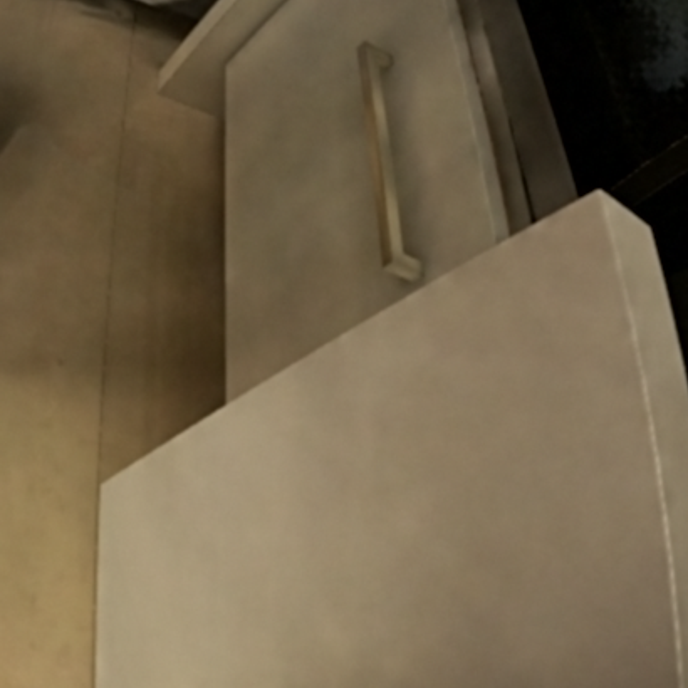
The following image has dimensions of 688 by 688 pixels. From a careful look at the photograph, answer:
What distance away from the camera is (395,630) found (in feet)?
0.52

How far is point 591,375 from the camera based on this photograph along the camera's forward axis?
13.8 centimetres

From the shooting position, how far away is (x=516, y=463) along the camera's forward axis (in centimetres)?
14.6

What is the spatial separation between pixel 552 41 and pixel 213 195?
1.853 feet

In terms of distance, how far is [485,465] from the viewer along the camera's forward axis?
0.497 feet

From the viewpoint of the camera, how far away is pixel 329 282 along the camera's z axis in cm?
69.9

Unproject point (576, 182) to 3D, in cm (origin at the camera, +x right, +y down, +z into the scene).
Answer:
(14.9, -10.9, 51.3)

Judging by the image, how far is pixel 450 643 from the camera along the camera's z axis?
145 millimetres

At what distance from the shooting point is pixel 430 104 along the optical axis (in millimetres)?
652

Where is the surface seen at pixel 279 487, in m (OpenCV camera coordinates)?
(-0.016, 0.036, 0.201)

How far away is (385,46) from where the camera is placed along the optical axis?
72.4 cm

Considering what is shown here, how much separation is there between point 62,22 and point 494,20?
0.63 m

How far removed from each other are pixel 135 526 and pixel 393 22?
0.60 metres

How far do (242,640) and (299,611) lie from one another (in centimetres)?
2.5

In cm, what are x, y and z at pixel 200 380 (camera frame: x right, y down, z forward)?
(-15.8, 3.9, 89.4)

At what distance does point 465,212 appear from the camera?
589 millimetres
